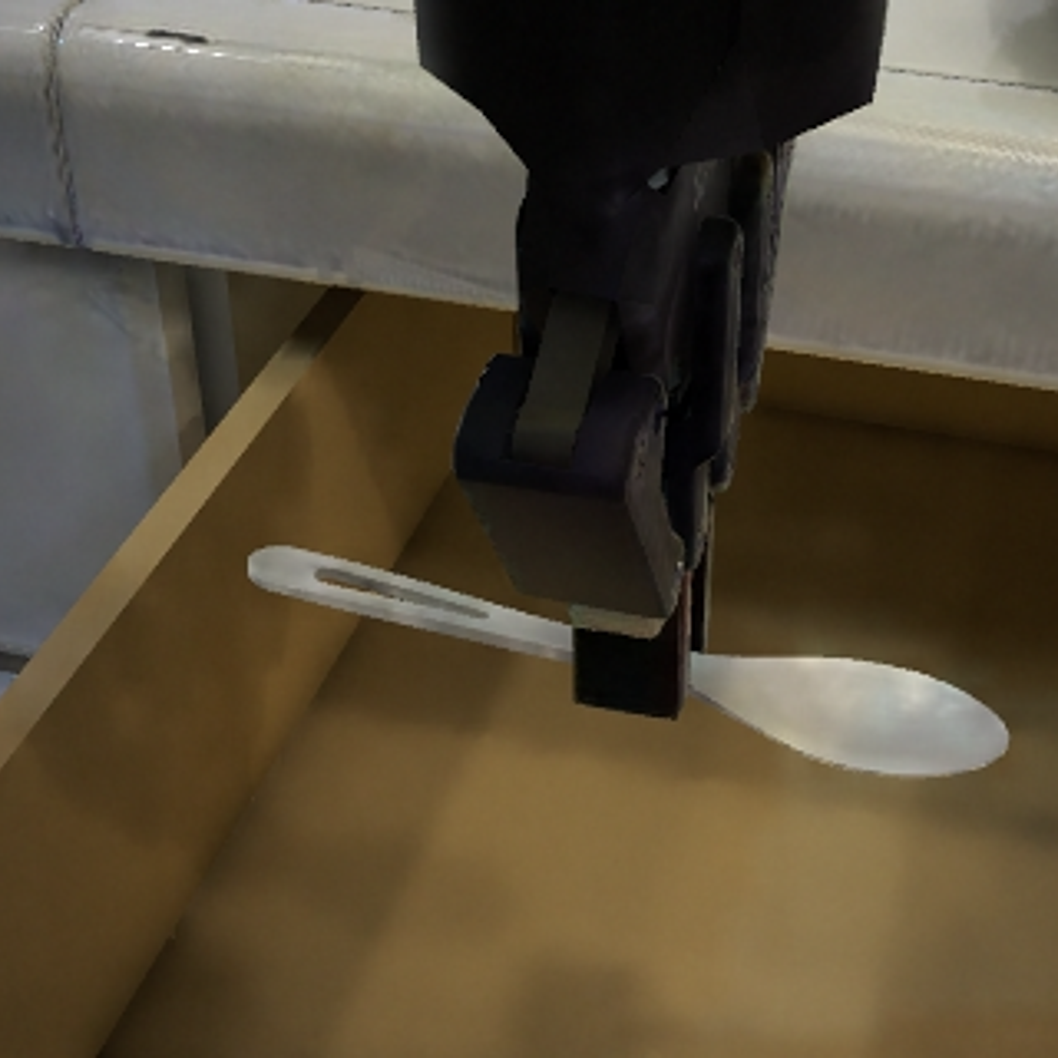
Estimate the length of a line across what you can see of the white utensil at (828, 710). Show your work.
Real span ≈ 6.2 cm
Endpoints: (687, 687), (1008, 741)
Span in the image = √((1008 − 687)² + (741 − 687)²) = 326 px
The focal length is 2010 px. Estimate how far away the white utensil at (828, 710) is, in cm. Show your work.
Distance = focal length × real span ÷ span in the image = 2010 × 6.2 ÷ 326 = 38.2 cm
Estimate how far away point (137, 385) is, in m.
0.56
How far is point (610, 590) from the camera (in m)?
0.33
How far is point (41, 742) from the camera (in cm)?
42.2
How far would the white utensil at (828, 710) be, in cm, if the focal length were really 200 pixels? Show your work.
Distance = focal length × real span ÷ span in the image = 200 × 6.2 ÷ 326 = 3.8 cm
